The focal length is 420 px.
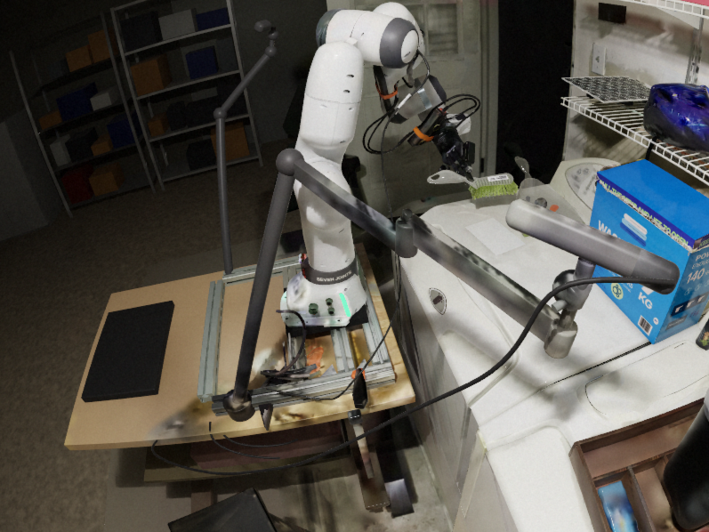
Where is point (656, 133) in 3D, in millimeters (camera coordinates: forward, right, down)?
(794, 716, -309)

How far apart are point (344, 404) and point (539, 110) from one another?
2290mm

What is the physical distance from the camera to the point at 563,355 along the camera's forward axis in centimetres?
39.7

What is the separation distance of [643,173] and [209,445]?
131.6 centimetres

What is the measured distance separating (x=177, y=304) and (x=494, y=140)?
6.568 ft

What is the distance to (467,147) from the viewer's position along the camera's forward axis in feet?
3.493

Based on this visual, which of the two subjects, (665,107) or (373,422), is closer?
(665,107)

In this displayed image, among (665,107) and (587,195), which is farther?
(587,195)

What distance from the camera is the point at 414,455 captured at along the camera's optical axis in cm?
154.3

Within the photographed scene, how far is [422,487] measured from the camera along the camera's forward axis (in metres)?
1.427

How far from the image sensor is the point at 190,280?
1319 mm

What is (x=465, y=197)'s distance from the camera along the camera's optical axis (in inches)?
102.11

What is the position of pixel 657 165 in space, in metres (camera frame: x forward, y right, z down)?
(1.113, 0.994, -0.323)

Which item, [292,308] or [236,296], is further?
[236,296]

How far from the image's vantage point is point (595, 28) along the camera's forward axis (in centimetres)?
118.1

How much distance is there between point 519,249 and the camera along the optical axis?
1042 mm

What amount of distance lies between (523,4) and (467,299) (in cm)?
196.0
